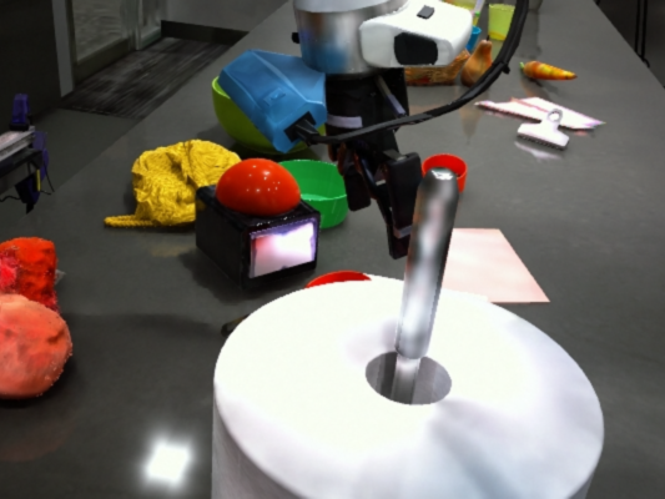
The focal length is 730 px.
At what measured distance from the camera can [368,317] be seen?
0.363m

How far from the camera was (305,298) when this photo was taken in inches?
14.67

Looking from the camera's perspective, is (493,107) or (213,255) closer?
(213,255)

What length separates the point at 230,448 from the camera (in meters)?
0.287

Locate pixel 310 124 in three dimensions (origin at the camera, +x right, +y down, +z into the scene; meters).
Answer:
(-0.015, -0.084, 0.492)

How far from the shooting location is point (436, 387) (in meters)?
0.340

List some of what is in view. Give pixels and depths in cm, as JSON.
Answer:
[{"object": "paper towel holder", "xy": [413, 336], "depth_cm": 30.2}, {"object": "black box", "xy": [255, 242], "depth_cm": 73.7}]

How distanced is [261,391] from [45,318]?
35.0cm

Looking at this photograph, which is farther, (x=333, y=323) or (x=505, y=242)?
(x=505, y=242)

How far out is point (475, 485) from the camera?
26.9cm

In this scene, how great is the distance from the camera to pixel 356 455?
10.93 inches

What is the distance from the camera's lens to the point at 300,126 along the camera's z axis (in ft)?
1.621

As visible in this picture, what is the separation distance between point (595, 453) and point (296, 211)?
1.687 ft

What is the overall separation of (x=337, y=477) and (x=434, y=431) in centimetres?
4.8

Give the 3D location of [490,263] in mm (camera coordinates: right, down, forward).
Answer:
(186, 17, 857)

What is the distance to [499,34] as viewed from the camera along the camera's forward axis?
1895 millimetres

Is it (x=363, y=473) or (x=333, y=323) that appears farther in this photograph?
(x=333, y=323)

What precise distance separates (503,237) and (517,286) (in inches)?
4.56
